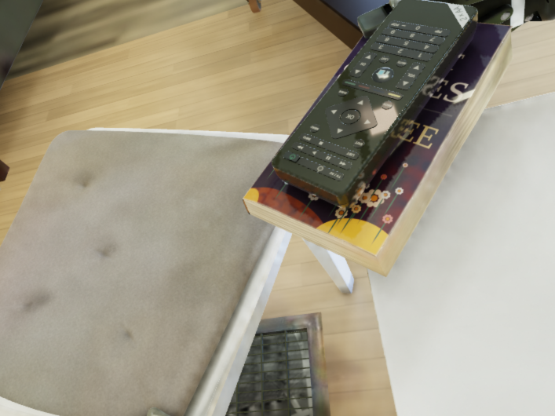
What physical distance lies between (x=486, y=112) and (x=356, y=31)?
0.78 metres

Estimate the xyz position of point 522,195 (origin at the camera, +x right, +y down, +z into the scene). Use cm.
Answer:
(16.8, -0.9, 34.1)

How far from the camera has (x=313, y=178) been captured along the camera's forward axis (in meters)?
0.28

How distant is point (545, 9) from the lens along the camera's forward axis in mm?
359

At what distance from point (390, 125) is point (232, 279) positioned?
32.1 centimetres

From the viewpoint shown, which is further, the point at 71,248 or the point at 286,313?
the point at 286,313

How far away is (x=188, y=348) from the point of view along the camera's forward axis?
516 mm

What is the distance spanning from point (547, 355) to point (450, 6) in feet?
0.73

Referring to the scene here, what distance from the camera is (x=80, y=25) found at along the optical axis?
6.420 feet

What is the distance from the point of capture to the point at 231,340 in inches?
21.05

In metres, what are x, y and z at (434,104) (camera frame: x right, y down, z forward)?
(0.101, -0.067, 0.313)

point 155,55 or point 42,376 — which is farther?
point 155,55

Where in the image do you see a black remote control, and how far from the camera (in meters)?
(316, 150), 0.287 meters

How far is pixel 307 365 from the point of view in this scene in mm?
967

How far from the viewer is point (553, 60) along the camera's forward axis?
46.28 inches

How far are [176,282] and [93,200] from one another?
8.21 inches

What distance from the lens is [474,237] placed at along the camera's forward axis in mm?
334

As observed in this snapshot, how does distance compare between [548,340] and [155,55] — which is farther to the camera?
[155,55]
